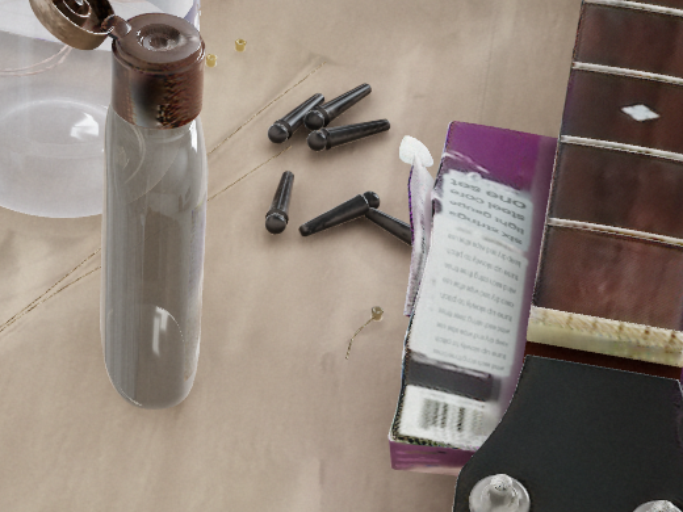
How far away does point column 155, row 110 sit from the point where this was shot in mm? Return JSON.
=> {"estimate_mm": 869}
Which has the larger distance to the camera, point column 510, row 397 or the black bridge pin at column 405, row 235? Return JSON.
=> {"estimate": "black bridge pin at column 405, row 235"}
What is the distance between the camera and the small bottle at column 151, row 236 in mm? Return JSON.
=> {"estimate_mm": 880}
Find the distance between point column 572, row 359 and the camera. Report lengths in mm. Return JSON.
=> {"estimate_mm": 842}
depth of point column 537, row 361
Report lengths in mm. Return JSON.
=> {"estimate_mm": 839}
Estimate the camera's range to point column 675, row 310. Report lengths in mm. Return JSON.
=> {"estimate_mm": 848}
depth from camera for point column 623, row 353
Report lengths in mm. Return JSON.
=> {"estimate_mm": 842}
